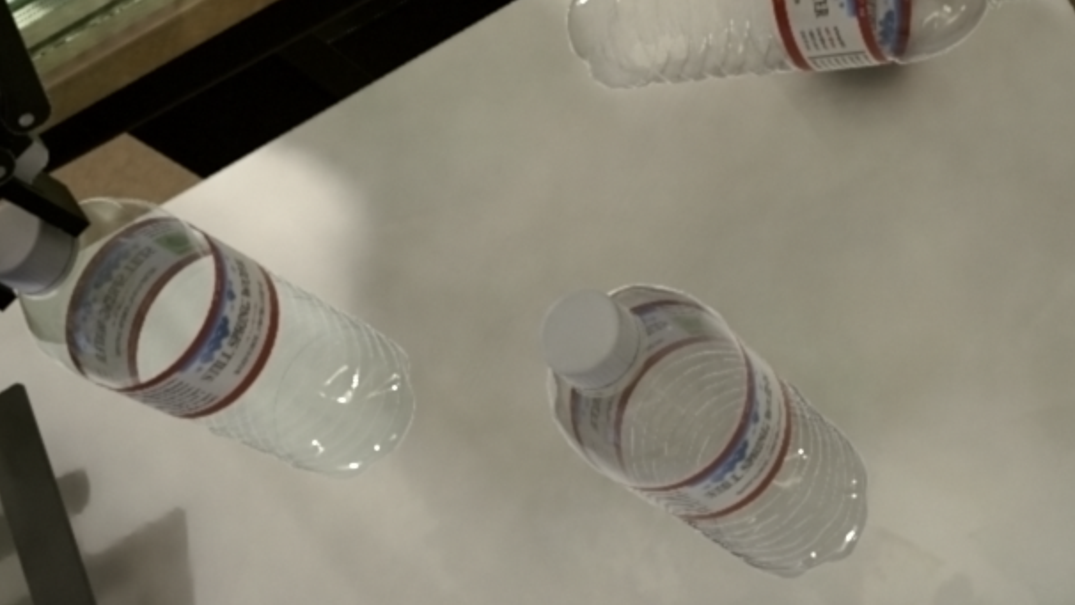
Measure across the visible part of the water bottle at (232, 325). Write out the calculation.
Physical size ≈ 6.0 cm
Edge pixels: (179, 418), (266, 268)
Size in pixels = sqrt((266 - 179)^2 + (418 - 268)^2) = 173 px
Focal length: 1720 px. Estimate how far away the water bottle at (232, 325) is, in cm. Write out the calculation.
Distance from the camera = focal length * physical size / size in pixels = 1720 * 6.0 / 173 = 59.7 cm
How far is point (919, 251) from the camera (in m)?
0.680
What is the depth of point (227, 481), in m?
0.785
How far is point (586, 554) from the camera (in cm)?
69.0
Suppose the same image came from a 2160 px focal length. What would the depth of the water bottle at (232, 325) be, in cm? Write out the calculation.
Distance from the camera = focal length * physical size / size in pixels = 2160 * 6.0 / 173 = 74.9 cm
